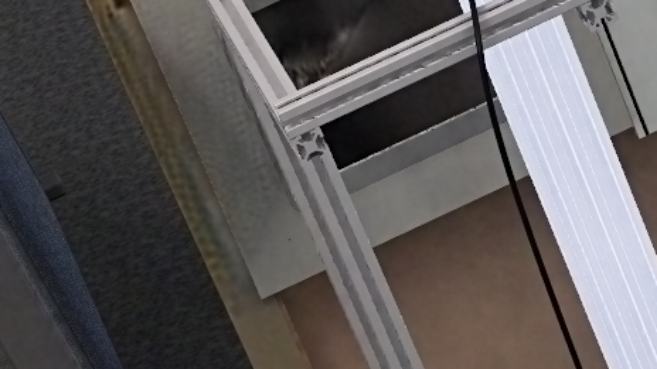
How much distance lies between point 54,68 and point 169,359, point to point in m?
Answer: 0.71 m
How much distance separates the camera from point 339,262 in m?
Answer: 2.97 m
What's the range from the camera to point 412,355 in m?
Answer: 2.72 m
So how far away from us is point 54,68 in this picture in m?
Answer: 4.57 m
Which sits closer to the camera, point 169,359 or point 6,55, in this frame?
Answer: Point 169,359
